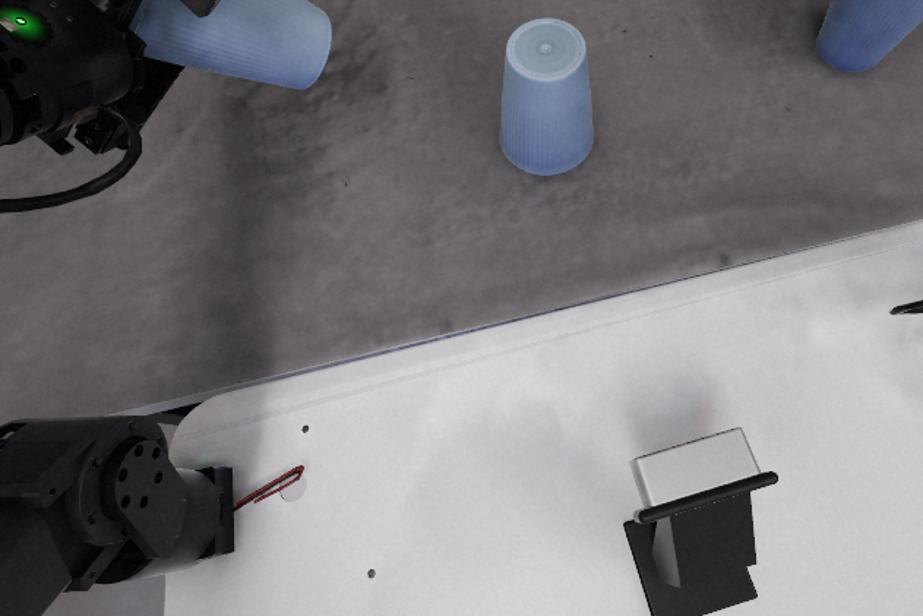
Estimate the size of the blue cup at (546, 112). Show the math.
Real size ≈ 12.7 cm
Opposite edges: (546, 17), (546, 175)
Apparent size = 175 - 17 = 158 px
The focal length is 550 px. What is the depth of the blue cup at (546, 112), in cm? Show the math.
Distance from the camera = focal length · real size / apparent size = 550 · 12.7 / 158 = 44.2 cm
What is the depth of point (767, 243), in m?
0.443
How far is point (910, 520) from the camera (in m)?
0.353
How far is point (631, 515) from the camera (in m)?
0.365
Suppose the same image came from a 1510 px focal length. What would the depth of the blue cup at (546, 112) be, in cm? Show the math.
Distance from the camera = focal length · real size / apparent size = 1510 · 12.7 / 158 = 121.4 cm
